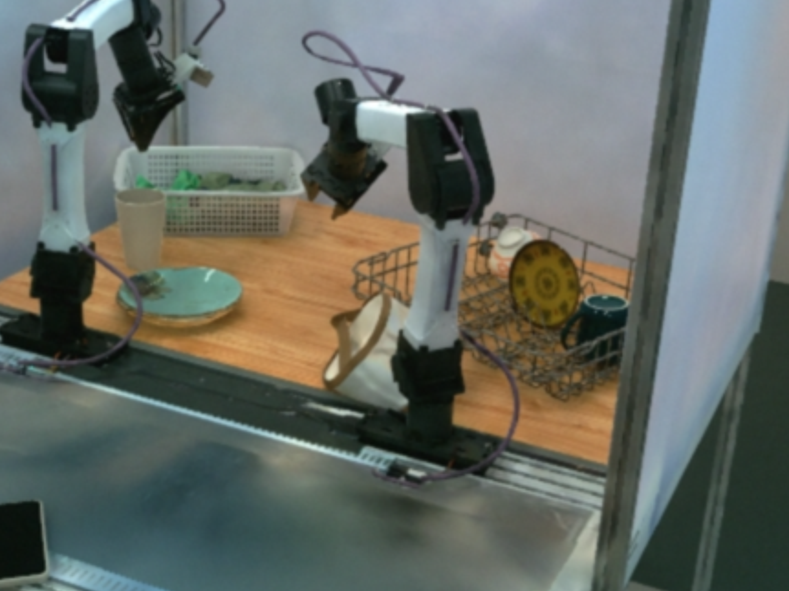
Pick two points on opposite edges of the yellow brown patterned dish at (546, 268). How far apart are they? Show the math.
Physical size ~ 14.1 cm
Edges: (544, 240), (544, 323)
Size in the image = 323 - 240 = 83 px
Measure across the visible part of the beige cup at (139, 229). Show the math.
Physical size ~ 7.4 cm
Edges: (119, 229), (162, 229)
Size in the image = 162 - 119 = 43 px
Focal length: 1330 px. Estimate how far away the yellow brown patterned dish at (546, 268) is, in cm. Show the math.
Depth = focal length * physical size / size in the image = 1330 * 14.1 / 83 = 225.9 cm
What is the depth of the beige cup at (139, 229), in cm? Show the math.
Depth = focal length * physical size / size in the image = 1330 * 7.4 / 43 = 228.9 cm
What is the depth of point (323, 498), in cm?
169.9
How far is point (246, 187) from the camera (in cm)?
258.5
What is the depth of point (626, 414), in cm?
135.9
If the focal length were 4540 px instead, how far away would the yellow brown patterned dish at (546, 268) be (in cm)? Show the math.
Depth = focal length * physical size / size in the image = 4540 * 14.1 / 83 = 771.3 cm
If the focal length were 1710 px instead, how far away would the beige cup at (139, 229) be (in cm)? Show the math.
Depth = focal length * physical size / size in the image = 1710 * 7.4 / 43 = 294.3 cm
